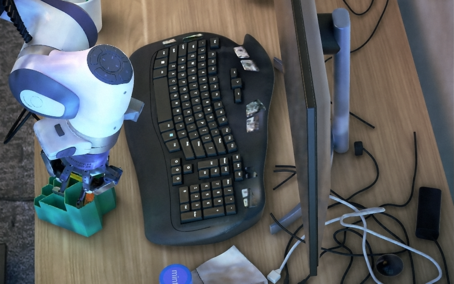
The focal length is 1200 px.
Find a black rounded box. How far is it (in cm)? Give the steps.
Position in the image: (424, 203)
Endpoints: (416, 212), (440, 214)
Size in pixels = √((440 - 416)² + (214 - 212)²) = 24 px
Real size ≈ 4.0 cm
Depth = focal length · real size / size in pixels = 1200 · 4.0 / 24 = 200.0 cm
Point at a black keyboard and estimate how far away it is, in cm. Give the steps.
Position in the image: (215, 185)
Endpoints: (125, 133), (267, 144)
Size in pixels = √((267 - 125)² + (144 - 133)²) = 142 px
Real size ≈ 27.6 cm
Depth = focal length · real size / size in pixels = 1200 · 27.6 / 142 = 233.2 cm
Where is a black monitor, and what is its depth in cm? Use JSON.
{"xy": [298, 48], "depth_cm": 169.2}
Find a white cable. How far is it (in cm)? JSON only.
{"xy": [362, 212], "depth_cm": 208.9}
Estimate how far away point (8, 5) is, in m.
1.734
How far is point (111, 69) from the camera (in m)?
1.728
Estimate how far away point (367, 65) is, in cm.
234.9
